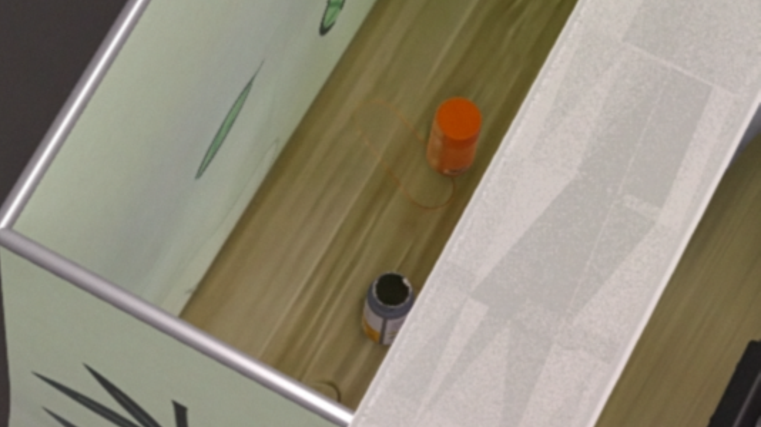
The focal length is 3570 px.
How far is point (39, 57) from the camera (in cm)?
483.6
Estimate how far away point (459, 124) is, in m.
3.903
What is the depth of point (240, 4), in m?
3.261
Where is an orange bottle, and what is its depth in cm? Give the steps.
Location: (449, 155)
Opposite edges: (427, 147), (474, 155)
Size in the image = √((474 - 427)² + (155 - 147)²) = 48 px
Real size ≈ 5.3 cm
Distance from the camera = focal length · real size / size in the image = 3570 · 5.3 / 48 = 394.2 cm
